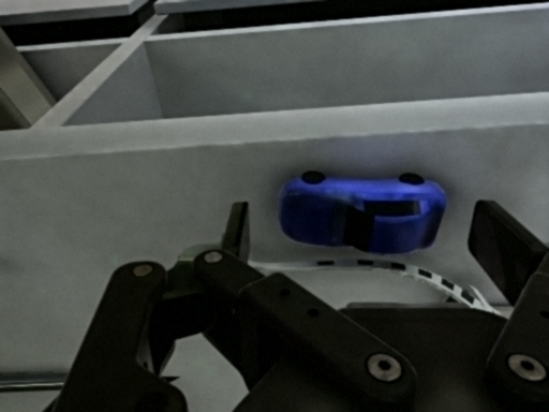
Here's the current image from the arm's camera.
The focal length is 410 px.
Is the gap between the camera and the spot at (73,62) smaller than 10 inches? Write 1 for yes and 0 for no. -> 0
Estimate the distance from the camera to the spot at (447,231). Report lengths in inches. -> 7.6 inches
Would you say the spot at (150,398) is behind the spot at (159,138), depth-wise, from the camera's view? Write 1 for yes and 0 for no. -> 0
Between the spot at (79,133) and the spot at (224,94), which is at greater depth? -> The spot at (224,94)
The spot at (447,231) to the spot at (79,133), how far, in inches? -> 6.9 inches
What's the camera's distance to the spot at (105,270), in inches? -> 8.3 inches
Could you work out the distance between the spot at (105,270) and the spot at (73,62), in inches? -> 8.4 inches
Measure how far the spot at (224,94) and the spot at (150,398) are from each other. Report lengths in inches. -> 12.2 inches
